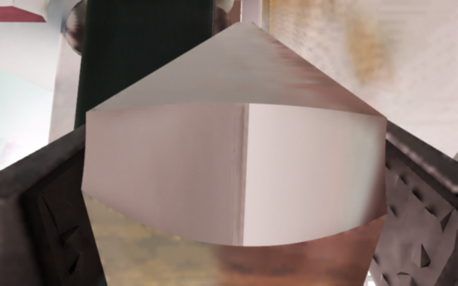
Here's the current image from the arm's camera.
Prompt: Please find the distance between the spot at (84, 29) and the gripper's fingertips.
Response: Approximately 20.5 cm.

Prompt: Please find the distance between the spot at (238, 216) and the gripper's fingertips.
Response: Approximately 38.0 cm.

Prompt: Please find the distance between the spot at (183, 18) and the gripper's fingertips.
Response: Approximately 17.2 cm.

